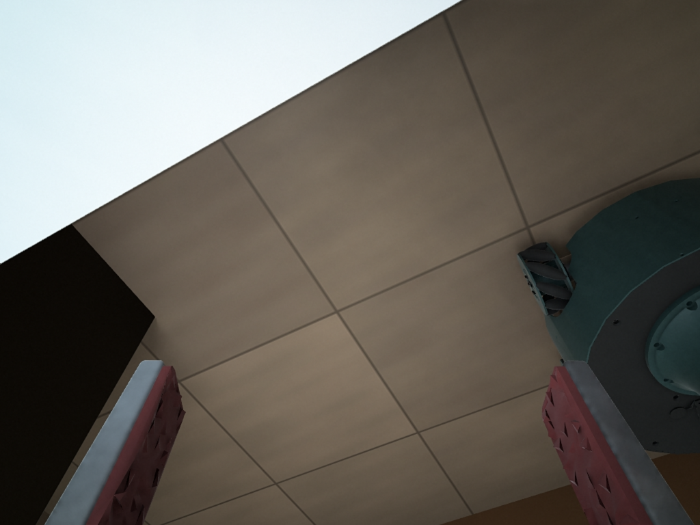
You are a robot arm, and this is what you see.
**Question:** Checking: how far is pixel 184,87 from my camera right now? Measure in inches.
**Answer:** 6.3 inches.

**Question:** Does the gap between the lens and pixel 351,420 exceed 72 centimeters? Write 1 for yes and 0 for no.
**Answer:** 1

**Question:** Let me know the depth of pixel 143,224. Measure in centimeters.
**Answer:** 101.1 centimeters.

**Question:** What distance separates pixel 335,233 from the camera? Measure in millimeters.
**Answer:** 1022 millimeters.

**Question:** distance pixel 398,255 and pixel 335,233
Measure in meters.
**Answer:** 0.143 meters.

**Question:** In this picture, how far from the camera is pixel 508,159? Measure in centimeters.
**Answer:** 94.4 centimeters.

